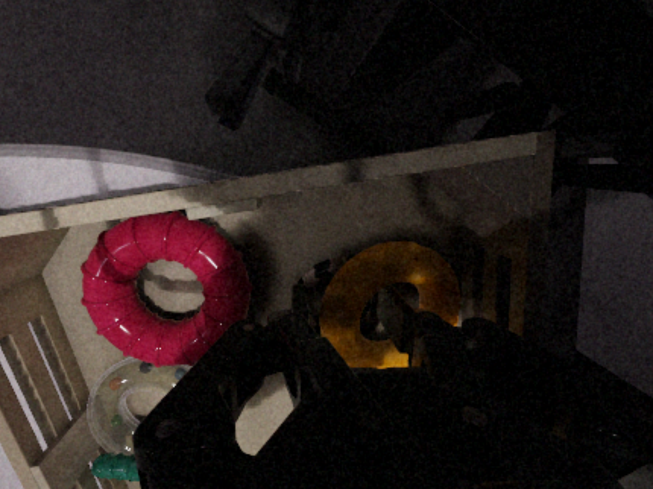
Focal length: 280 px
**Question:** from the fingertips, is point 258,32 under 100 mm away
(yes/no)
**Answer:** no

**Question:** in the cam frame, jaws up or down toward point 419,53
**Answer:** In the gripper's camera frame, the direction toward point 419,53 is up.

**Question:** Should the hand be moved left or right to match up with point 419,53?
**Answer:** With the gripper as reference, point 419,53 sits to the right.

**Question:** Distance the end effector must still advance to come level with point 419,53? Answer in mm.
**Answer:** The forward offset of point 419,53 from the gripper's fingertips along the gripper's axis is 263 mm.

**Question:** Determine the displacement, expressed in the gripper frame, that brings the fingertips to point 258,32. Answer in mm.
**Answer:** The TCP reaches point 258,32 after a tool-frame translation of 49 mm to the left, 161 mm up and 60 mm forward.

